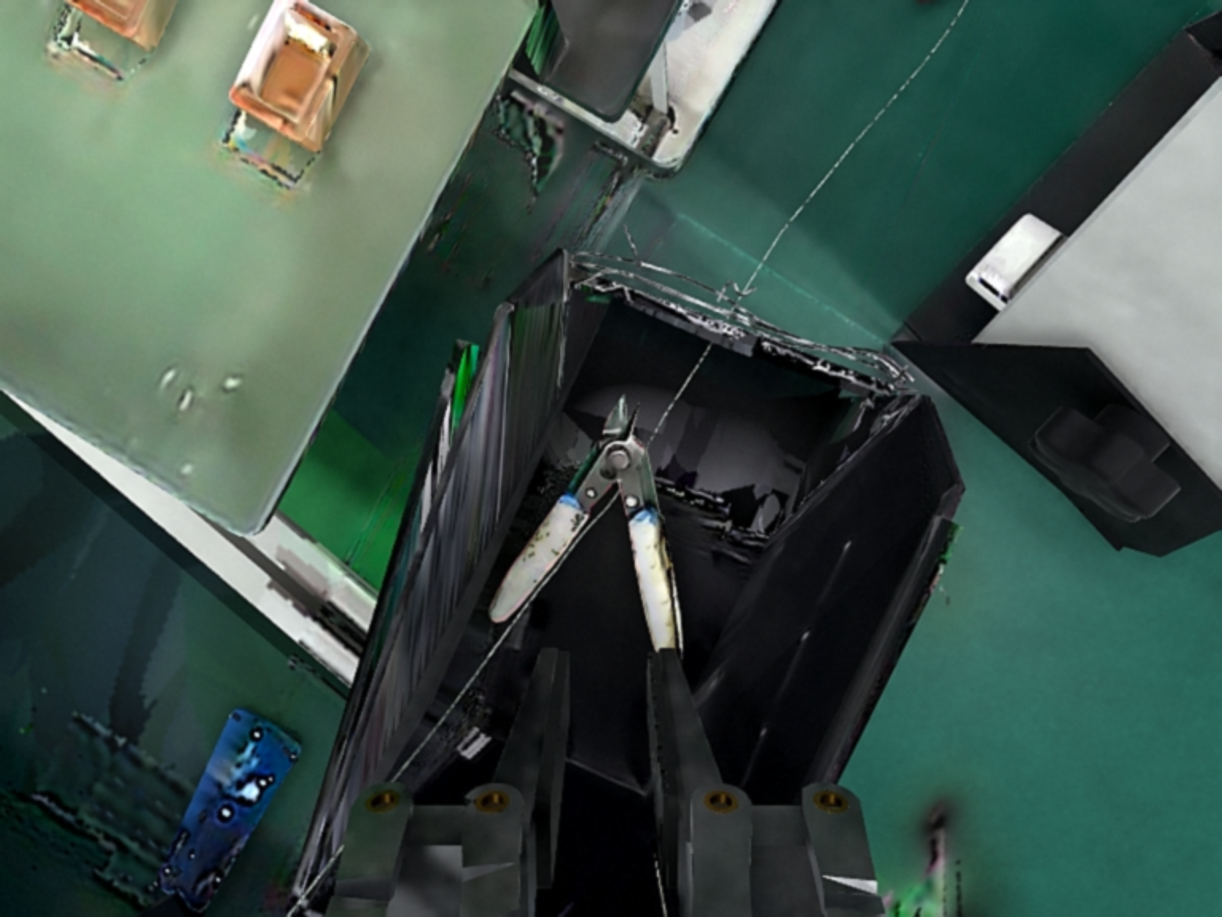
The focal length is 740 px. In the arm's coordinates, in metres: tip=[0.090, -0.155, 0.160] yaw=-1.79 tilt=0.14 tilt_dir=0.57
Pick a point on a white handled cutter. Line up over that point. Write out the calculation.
White handled cutter: at (621, 451)
Spot straight below the gripper: (633, 587)
Offset right in the picture ≈ -0.001 m
Offset up in the picture ≈ 0.059 m
Picture right, in the arm's axes = (cos(yaw), sin(yaw)) = (cos(-1.79), sin(-1.79)) = (-0.217, -0.976)
Picture up, in the arm's axes = (-sin(yaw), cos(yaw)) = (0.976, -0.217)
Move = offset right * picture right + offset up * picture up = -0.001 * (-0.217, -0.976) + 0.059 * (0.976, -0.217) = (0.058, -0.012) m
New position = tip + move = (0.090, -0.155) + (0.058, -0.012) = (0.148, -0.167) m
Length of the move = sqrt(0.058^2 + (-0.012)^2) = 0.059 m
Already lined up (within 0.02 m)? 0.059 >= 0.02, so no
